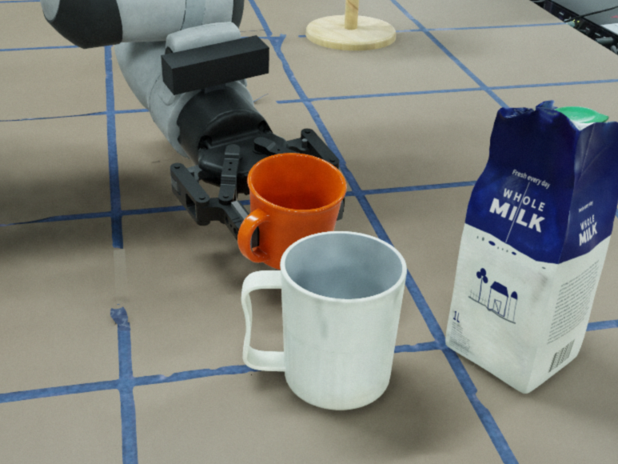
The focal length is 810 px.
[request] the depth at point column 483, row 317 (millimetres)?
[reply] 572 mm
[request] From this vantage point, how far off is the white cup located at column 333, row 294 (millimetres)?
[reply] 591 mm
[request] Which sits closer to the camera, the orange cup located at column 277, row 186 or the light wooden cup stand located at column 348, row 26, in this frame?
[reply] the orange cup
[request] How far back from the lens is point column 290, row 146 (millimetres)?
[reply] 725 mm
[request] How far away does point column 464, row 34 sit from the point where this was shot (millimetres)?
[reply] 1255 mm
[request] Compute the depth of point column 607, row 380 in camera coordinates. In millimetres, please.
[reply] 589 mm
[request] How much extra depth does point column 435, row 66 have over point column 66, row 458 (millimetres)?
[reply] 621 mm
[request] Length of the straight line joining the white cup located at column 333, row 294 and the light wooden cup stand located at column 348, row 26 (millimetres)?
[reply] 720 mm
